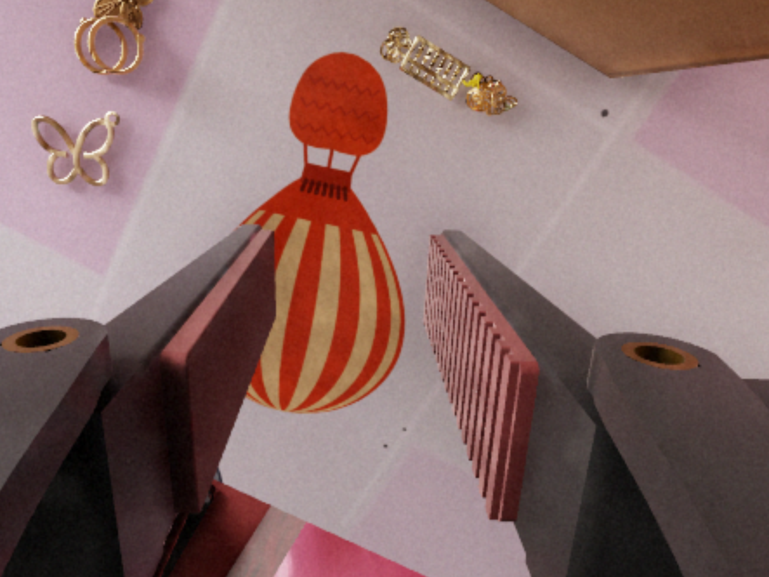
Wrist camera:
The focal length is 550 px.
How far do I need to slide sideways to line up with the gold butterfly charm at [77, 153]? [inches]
2.8in to the left
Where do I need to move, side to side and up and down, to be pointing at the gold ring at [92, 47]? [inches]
2.4in to the left, then 2.0in up
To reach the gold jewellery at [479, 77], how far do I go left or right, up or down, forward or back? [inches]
1.2in to the right, then 1.7in up, then 0.8in forward
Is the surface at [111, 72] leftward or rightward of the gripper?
left
